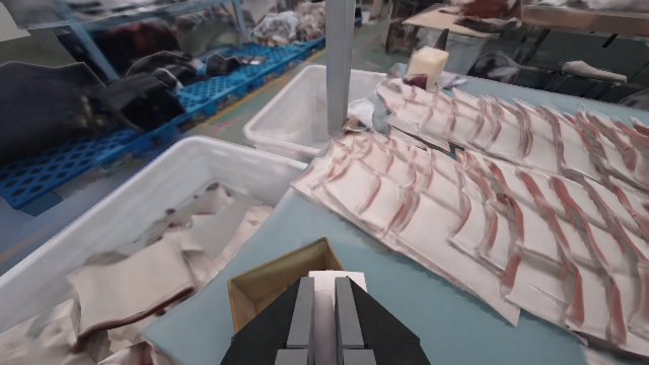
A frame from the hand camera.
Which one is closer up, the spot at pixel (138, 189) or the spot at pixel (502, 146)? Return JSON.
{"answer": "spot at pixel (502, 146)"}
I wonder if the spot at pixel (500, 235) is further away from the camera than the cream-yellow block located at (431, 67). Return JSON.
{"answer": false}
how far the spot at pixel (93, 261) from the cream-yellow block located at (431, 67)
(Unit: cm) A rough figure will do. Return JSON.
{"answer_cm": 132}
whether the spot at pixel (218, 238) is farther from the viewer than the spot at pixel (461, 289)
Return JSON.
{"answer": true}
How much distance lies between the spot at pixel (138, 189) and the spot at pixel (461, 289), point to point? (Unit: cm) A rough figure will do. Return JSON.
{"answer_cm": 101}
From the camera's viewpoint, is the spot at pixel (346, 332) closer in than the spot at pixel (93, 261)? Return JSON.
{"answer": true}
